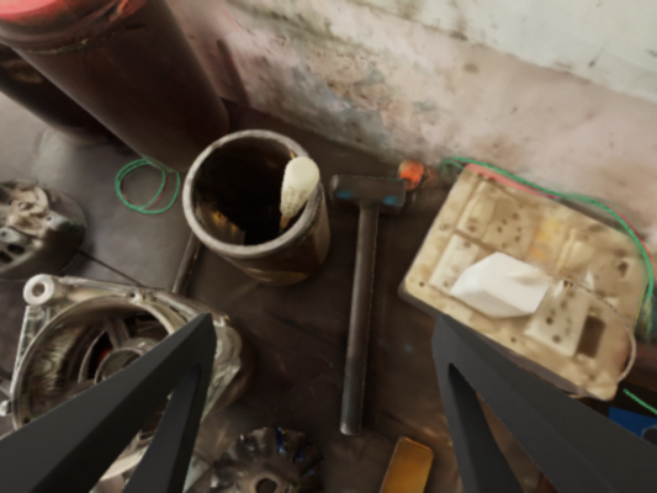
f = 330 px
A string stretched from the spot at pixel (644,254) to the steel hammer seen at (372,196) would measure 26.5 cm.
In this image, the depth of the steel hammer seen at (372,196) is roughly 38.0 cm.
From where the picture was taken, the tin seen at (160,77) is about 31.3 cm away.
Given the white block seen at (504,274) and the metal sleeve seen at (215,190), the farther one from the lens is the metal sleeve.
